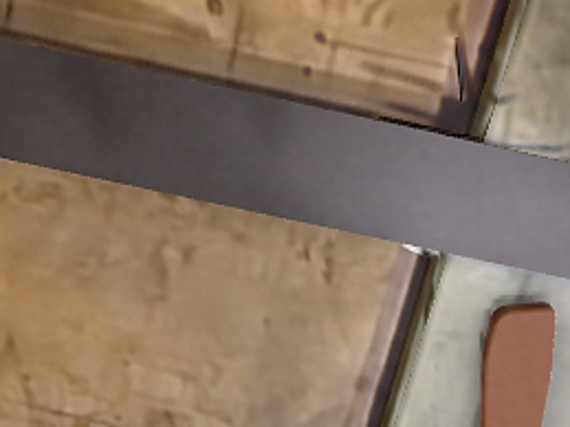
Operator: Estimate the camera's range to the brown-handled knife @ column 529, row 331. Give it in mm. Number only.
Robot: 316
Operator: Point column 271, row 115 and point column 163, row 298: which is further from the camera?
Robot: point column 163, row 298
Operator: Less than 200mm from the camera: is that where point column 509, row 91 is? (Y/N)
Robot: N
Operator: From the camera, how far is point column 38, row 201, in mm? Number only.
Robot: 336
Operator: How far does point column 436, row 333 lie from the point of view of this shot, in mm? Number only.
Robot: 328
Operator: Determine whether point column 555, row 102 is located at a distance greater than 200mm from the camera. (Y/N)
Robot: Y
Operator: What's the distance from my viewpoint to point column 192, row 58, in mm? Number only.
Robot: 312
